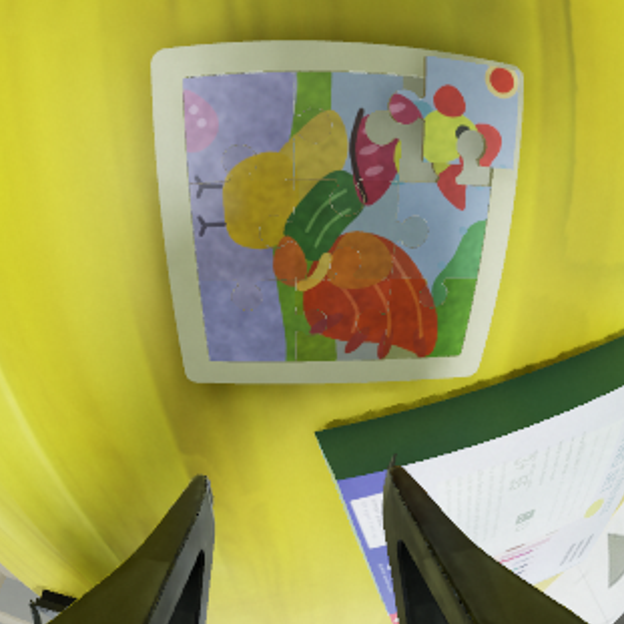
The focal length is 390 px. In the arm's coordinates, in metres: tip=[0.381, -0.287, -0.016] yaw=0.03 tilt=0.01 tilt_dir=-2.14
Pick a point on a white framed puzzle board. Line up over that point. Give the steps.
White framed puzzle board: pixel (165, 135)
Spot straight below the gripper: (296, 376)
Offset right in the image: about -0.036 m
Offset up in the image: about 0.084 m
Image right, in the arm's axes = (cos(yaw), sin(yaw)) = (cos(0.03), sin(0.03)) = (1.000, 0.030)
Image up, in the arm's axes = (-sin(yaw), cos(yaw)) = (-0.030, 1.000)
Move = offset right * image right + offset up * image up = -0.036 * (1.000, 0.030) + 0.084 * (-0.030, 1.000) = (-0.039, 0.083) m
Goal = tip + move = (0.381, -0.287) + (-0.039, 0.083) = (0.342, -0.204) m
Length of the move = sqrt((-0.039)^2 + 0.083^2) = 0.092 m
Lined up before the move (within 0.02 m)? 0.092 >= 0.02, so no
